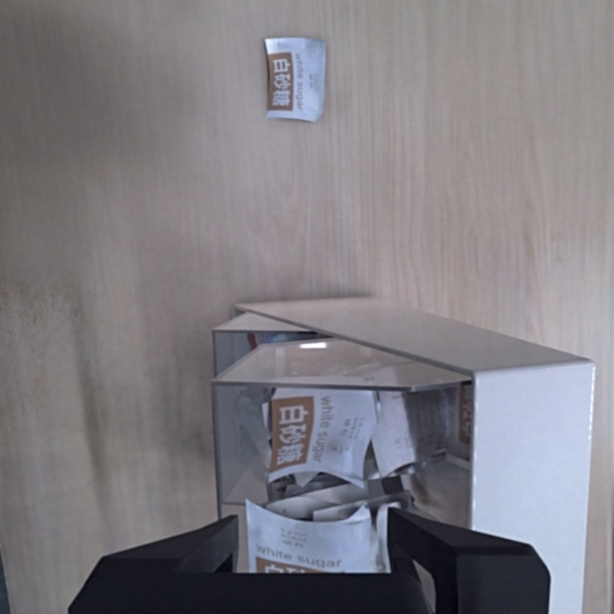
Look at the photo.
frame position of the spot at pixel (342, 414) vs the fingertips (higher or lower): higher
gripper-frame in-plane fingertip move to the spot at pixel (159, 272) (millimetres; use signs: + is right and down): (-118, -70)
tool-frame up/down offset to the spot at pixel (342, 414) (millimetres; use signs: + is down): -14
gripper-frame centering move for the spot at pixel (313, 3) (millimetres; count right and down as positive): (3, -282)
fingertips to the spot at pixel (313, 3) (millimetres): 404
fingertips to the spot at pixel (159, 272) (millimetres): 288
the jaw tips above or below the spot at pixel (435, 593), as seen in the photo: above
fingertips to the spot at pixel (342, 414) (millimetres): 82
